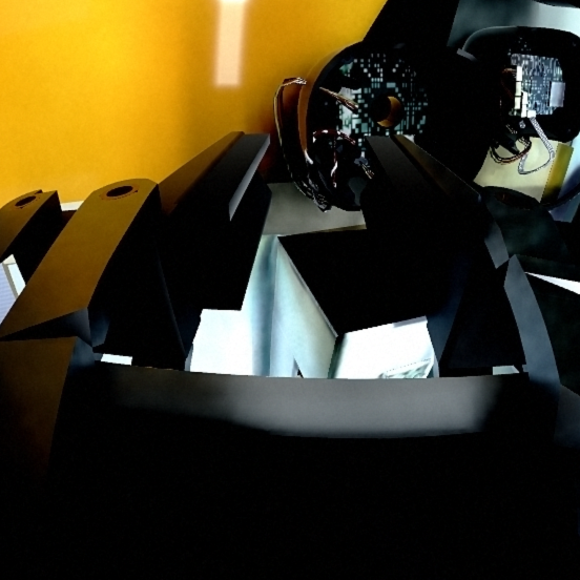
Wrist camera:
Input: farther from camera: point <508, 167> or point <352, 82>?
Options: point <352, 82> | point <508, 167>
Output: point <508, 167>
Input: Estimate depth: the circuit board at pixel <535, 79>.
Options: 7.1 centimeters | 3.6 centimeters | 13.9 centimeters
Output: 13.9 centimeters
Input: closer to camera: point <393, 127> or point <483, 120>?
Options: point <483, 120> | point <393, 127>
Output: point <483, 120>
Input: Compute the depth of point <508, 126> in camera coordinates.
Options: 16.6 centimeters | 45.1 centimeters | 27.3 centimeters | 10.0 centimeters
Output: 16.6 centimeters
